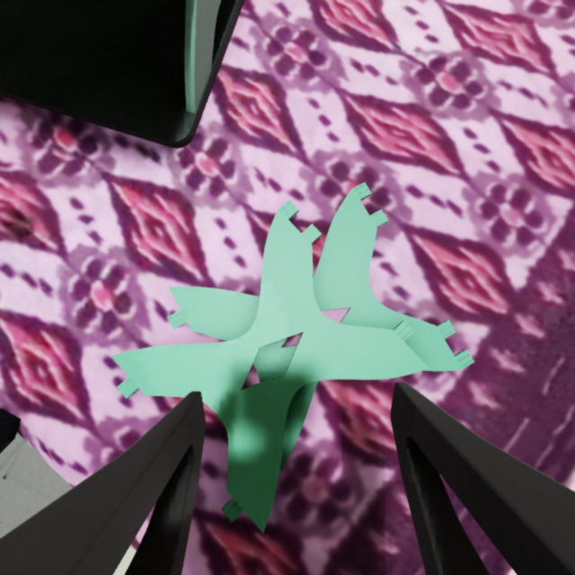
How far must I translate sideways so my jaws align with the surface at (124, 88)?
Left: 0.103 meters
How far must I translate sideways so my jaws align with the surface at (190, 378)?
Left: 0.056 meters
Is the surface at (294, 232) less than 0.3 meters away from the gripper tips or not? Answer yes or no.
Yes
In gripper-forward terms, how far away is the surface at (190, 378) from the tips?
0.079 meters
Gripper-frame vertical error to the surface at (124, 88)?
Up: 0.085 meters
How far must I push the gripper forward so the fingertips line up with the surface at (124, 88)?
0.180 meters
